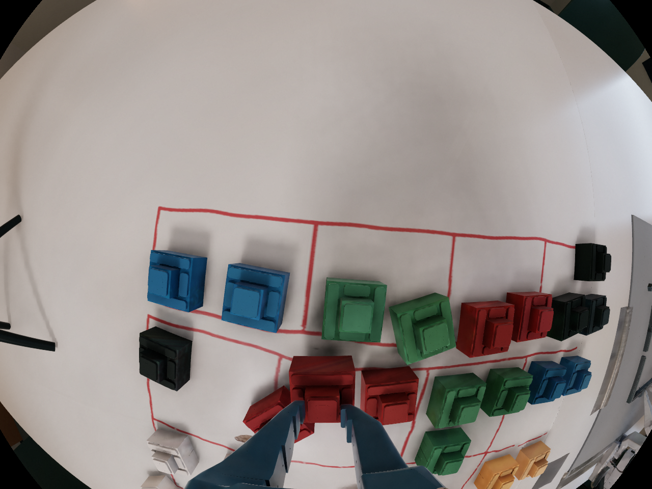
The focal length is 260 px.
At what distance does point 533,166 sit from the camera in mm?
155

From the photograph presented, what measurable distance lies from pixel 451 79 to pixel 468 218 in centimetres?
11.3

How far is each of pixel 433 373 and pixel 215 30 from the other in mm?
325

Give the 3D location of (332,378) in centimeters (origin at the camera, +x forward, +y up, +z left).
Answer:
(11.0, -6.3, -0.3)

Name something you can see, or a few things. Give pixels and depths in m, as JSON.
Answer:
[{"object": "black block", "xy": [591, 256], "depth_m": 0.133}, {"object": "red block", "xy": [312, 377], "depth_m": 0.110}, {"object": "orange block", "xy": [528, 455], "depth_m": 0.132}, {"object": "green block", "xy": [411, 322], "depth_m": 0.131}, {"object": "blue block", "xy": [264, 309], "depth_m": 0.131}]

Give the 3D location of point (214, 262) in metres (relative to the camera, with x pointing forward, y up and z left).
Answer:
(0.151, -0.011, 0.070)

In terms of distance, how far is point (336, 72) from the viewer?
0.157 meters

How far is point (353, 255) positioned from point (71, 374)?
30.5cm

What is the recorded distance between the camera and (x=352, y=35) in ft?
0.519

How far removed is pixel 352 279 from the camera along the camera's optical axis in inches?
5.80

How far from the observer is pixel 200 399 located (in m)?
0.148

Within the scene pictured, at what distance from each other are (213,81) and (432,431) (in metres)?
0.311

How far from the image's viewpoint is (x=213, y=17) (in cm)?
15.9

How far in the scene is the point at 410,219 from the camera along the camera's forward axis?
15.3 centimetres

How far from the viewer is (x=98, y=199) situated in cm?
15.3
